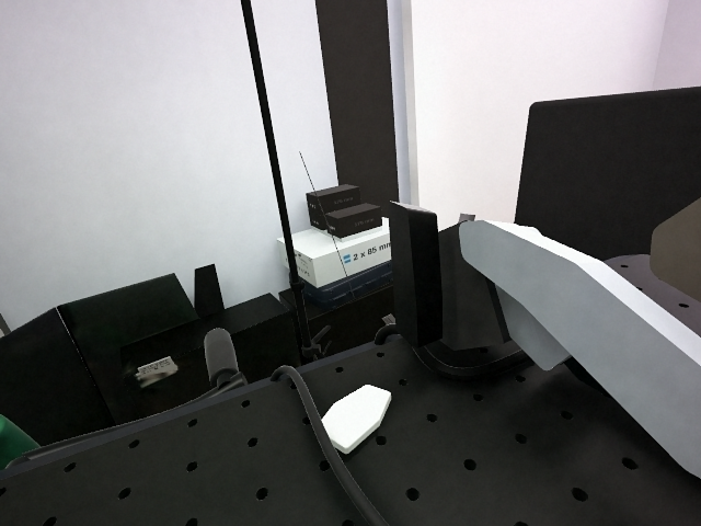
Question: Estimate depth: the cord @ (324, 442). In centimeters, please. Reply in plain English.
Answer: It's 16.1 centimetres away.

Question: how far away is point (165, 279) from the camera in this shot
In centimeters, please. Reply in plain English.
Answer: It's about 121.0 centimetres away.

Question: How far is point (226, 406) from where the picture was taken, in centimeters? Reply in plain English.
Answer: Maybe 21.2 centimetres.

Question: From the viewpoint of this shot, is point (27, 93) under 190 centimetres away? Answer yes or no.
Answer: Yes

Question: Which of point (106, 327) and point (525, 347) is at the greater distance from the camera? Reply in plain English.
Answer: That's point (106, 327).

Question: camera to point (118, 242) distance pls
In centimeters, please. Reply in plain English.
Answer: Looks like 118.0 centimetres.

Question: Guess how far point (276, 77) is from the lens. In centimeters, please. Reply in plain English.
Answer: 129.1 centimetres from the camera.

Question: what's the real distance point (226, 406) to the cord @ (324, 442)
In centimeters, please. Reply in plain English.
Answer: The distance is about 8.1 centimetres.

